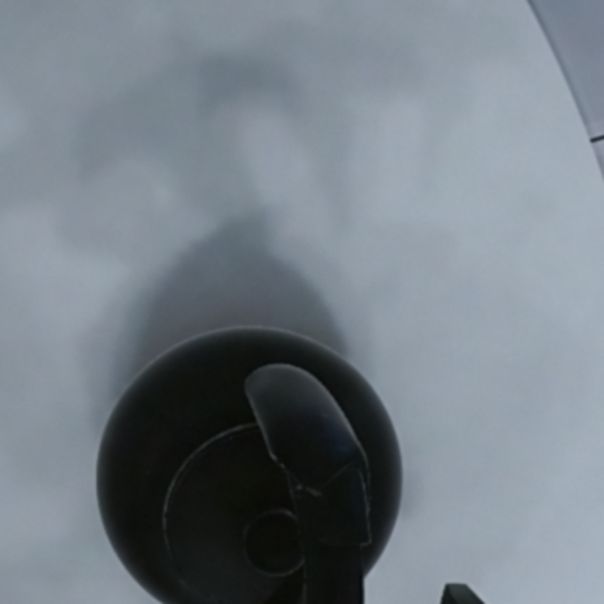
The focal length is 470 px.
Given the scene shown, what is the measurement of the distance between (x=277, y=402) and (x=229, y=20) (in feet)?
0.73

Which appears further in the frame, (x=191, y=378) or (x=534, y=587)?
(x=534, y=587)

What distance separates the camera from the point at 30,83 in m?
0.21

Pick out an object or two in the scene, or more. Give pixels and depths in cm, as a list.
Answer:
- black teapot (298, 406): 11.3 cm

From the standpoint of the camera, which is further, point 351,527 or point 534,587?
point 534,587

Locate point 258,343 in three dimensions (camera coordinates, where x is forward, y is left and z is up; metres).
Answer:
(0.171, 0.016, -0.015)

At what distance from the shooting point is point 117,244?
22.0 centimetres

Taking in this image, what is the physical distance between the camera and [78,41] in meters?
0.21

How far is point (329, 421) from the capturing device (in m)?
0.11

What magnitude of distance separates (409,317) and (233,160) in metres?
0.13

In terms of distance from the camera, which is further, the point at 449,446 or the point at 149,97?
the point at 449,446

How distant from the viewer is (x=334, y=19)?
0.25 m

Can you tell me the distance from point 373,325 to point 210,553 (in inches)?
5.96

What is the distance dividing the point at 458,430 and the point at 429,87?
0.700 ft

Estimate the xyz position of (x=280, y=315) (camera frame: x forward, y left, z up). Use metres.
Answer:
(0.240, 0.011, -0.007)

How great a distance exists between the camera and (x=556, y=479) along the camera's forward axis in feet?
0.95

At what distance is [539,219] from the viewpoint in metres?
0.28

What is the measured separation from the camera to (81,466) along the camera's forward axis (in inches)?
8.37
